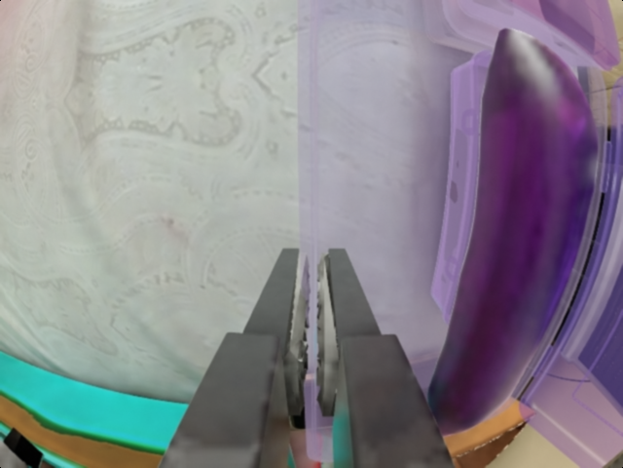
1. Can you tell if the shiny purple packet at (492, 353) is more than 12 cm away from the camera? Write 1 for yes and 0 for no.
0
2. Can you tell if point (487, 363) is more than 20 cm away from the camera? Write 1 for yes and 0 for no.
0
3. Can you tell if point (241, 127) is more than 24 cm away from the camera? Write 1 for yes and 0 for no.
0
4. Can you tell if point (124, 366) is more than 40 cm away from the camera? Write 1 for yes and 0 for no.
0
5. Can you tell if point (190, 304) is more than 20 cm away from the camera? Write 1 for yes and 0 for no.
0
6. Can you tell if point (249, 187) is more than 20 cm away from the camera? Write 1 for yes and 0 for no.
0
